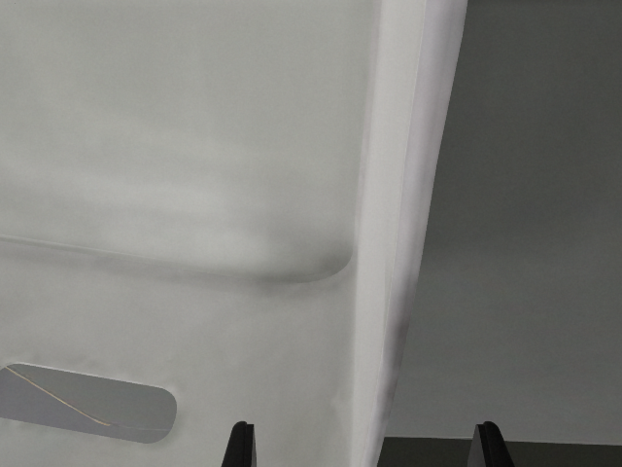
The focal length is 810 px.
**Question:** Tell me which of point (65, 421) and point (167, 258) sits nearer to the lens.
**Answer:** Point (167, 258).

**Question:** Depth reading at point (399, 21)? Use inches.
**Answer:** Roughly 4.1 inches from the viewpoint.

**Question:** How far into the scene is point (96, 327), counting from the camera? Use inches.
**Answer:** The camera is 11.9 inches from point (96, 327).

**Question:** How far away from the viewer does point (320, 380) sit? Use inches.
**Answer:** 11.1 inches.

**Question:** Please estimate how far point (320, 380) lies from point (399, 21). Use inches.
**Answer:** It comes to 7.6 inches.

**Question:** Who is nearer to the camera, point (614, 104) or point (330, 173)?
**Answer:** point (614, 104)

